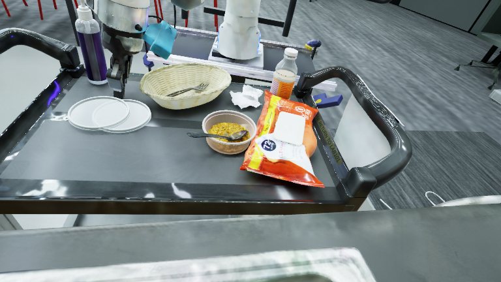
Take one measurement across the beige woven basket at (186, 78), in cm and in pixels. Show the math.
Real size ≈ 23.5 cm
Edges: (142, 93), (230, 77)
Size in the image = sqrt((230 - 142)^2 + (93 - 77)^2) = 89 px
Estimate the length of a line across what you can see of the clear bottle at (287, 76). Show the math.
Real size ≈ 6.2 cm
Edges: (274, 72), (296, 79)
Size in the image = sqrt((296 - 274)^2 + (79 - 72)^2) = 23 px
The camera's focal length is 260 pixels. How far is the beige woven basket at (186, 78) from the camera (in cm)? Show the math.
Distance = focal length * real size / size in the image = 260 * 23.5 / 89 = 68.7 cm
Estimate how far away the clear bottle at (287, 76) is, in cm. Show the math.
Distance = focal length * real size / size in the image = 260 * 6.2 / 23 = 70.1 cm
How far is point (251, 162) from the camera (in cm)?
49.5
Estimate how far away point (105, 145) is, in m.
0.511
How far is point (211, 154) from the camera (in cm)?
54.0
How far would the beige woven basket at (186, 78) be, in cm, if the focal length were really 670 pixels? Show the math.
Distance = focal length * real size / size in the image = 670 * 23.5 / 89 = 176.9 cm
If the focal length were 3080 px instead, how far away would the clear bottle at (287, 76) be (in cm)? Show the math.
Distance = focal length * real size / size in the image = 3080 * 6.2 / 23 = 830.3 cm
